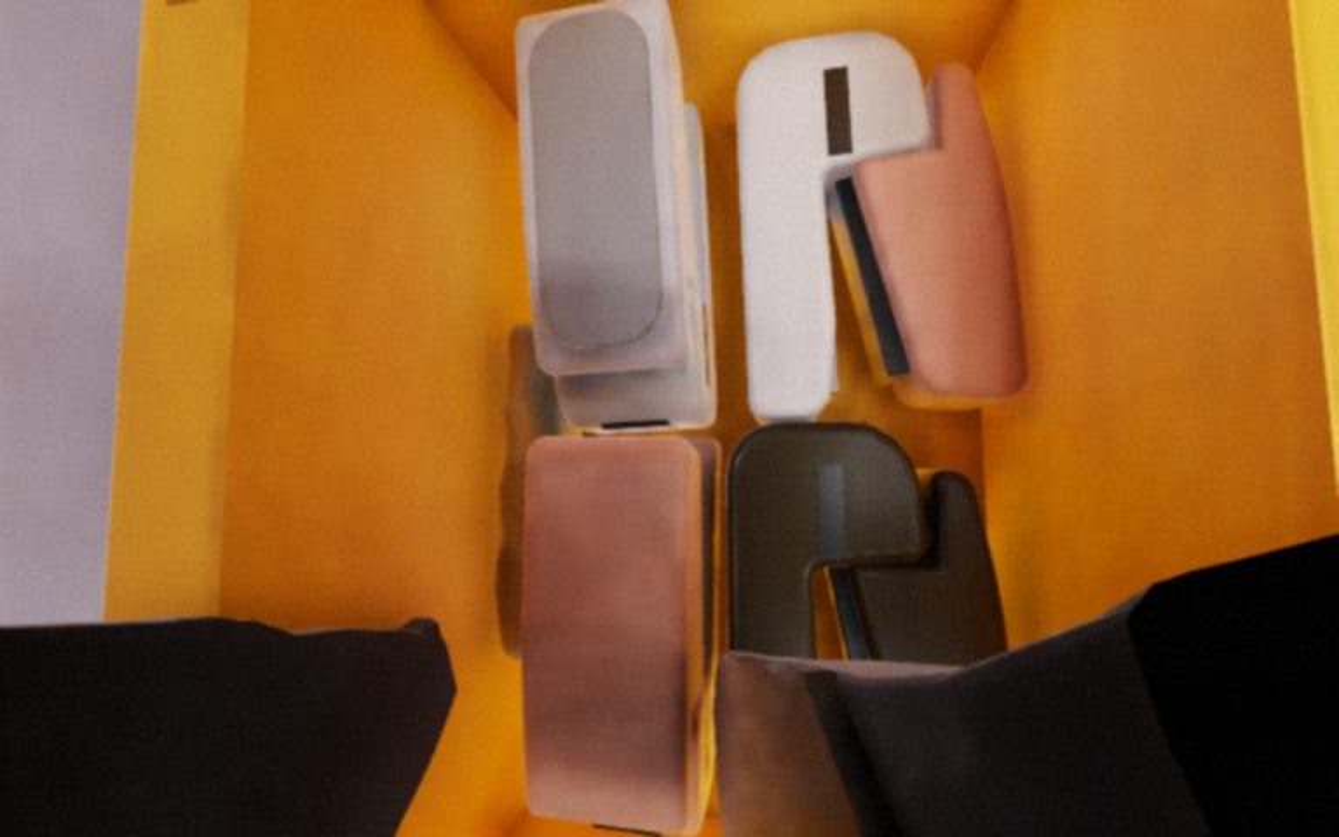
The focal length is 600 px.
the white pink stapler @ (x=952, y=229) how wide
4.2 centimeters
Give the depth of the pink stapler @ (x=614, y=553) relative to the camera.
8.3 centimeters
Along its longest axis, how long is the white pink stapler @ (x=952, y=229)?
5.9 centimeters
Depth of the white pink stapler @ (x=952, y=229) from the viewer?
9.6 centimeters
